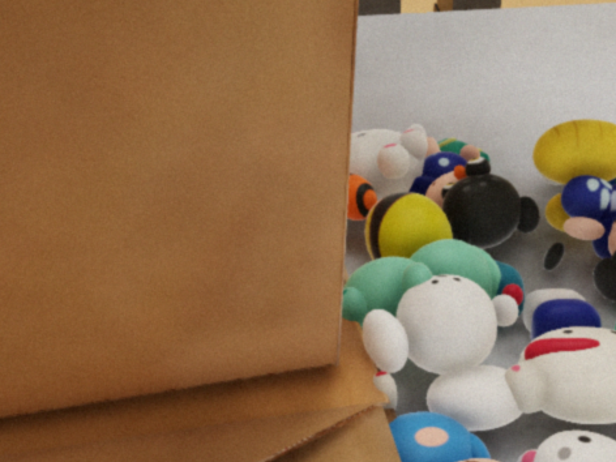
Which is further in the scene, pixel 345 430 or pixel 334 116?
pixel 345 430

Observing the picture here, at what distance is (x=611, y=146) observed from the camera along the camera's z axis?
1.084ft

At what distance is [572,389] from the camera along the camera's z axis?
0.833 ft

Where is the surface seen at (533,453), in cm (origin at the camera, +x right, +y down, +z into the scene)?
(6.4, 6.3, 24.4)

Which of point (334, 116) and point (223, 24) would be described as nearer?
point (223, 24)

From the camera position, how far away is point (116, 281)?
22.3 centimetres

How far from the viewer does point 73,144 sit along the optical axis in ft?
0.648

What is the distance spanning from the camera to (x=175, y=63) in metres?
0.192

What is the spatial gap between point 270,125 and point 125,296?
0.062 m

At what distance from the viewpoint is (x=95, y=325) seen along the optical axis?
0.230m

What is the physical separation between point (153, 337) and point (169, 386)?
0.021 metres

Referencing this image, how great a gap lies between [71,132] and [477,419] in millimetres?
144

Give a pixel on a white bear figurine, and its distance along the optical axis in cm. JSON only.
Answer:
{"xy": [479, 398], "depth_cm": 25.6}

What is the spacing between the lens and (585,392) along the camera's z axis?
253 millimetres

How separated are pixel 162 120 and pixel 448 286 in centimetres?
11.1

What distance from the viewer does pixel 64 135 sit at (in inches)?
7.70

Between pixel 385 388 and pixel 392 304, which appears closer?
pixel 385 388

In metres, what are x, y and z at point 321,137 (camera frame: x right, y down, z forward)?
(0.003, -0.023, 0.213)
